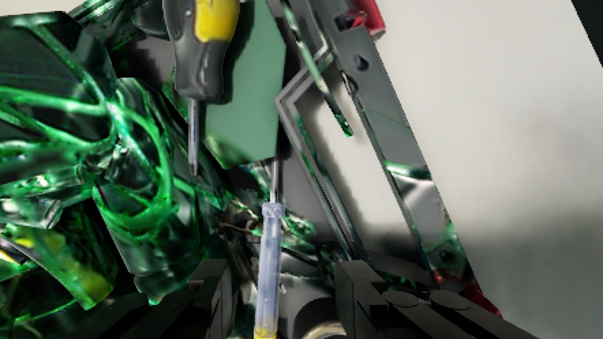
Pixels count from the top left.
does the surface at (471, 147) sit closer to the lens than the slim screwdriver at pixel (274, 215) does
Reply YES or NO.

NO

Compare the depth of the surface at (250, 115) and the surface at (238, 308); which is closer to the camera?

the surface at (250, 115)

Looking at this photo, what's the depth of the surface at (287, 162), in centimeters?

about 18.5 cm

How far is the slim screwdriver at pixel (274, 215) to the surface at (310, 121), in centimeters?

about 6.3 cm

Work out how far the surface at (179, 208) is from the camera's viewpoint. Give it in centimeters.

about 13.6 cm

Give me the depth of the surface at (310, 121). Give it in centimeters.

about 18.8 cm

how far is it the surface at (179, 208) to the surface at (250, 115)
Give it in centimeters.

about 5.8 cm

